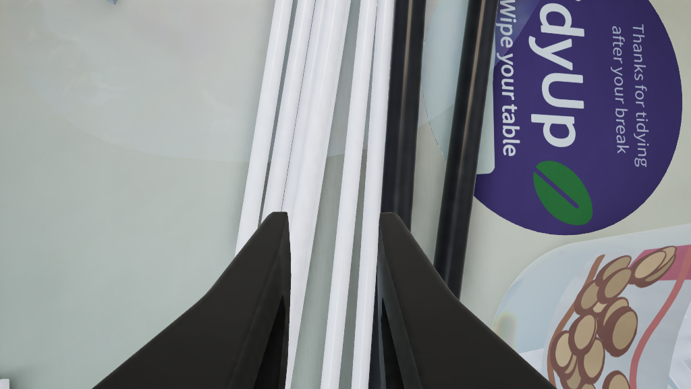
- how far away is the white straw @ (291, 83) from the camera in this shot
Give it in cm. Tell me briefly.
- Approximately 24.7 centimeters.
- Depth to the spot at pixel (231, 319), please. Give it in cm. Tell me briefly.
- About 8.7 centimeters from the camera.
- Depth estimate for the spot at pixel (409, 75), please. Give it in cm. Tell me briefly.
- Close to 25.5 centimeters.
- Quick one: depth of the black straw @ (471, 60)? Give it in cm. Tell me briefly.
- About 26.4 centimeters from the camera.
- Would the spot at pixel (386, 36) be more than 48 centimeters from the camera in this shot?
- No.
